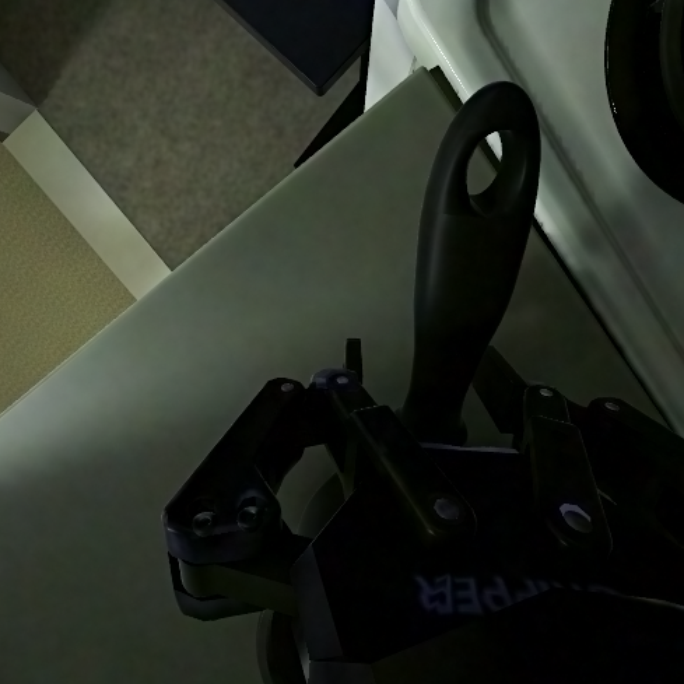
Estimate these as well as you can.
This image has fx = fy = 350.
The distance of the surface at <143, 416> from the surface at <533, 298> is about 25 centimeters.
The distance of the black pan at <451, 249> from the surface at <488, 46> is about 14 centimeters.
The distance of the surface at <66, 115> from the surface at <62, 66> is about 13 centimeters.
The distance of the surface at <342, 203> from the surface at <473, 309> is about 11 centimeters.
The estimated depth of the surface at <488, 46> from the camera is 16 centimeters.
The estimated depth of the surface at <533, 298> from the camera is 20 centimeters.
